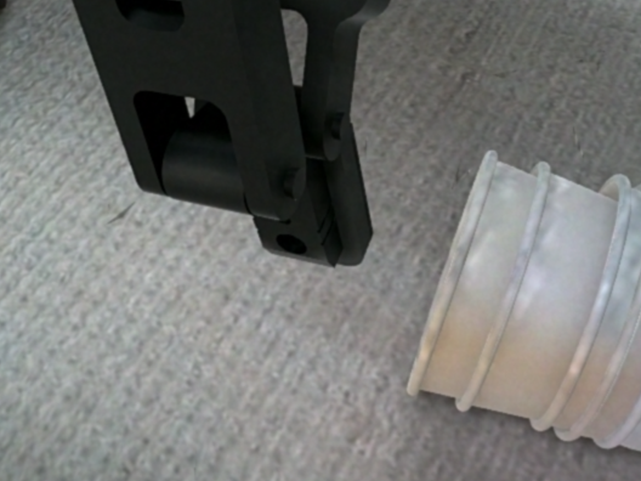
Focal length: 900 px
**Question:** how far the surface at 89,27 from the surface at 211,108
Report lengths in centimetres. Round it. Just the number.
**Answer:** 3

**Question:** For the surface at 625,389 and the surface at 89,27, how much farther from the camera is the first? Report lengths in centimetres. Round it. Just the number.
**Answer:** 11

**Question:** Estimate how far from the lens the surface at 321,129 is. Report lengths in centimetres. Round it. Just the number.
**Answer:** 14

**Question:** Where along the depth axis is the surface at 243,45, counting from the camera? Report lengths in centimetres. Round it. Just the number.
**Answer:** 11

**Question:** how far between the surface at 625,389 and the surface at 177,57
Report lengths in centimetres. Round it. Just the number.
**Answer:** 16

